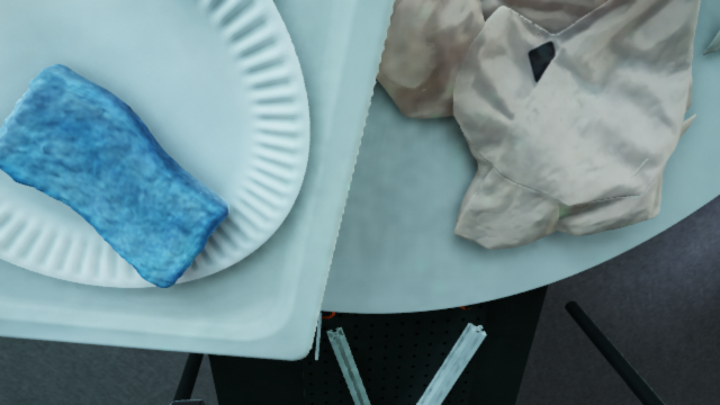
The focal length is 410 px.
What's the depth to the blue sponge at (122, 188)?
21.9 cm
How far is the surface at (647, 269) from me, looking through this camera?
152.2 cm
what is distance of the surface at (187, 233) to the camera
23.0 cm
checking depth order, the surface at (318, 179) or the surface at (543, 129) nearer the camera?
the surface at (318, 179)
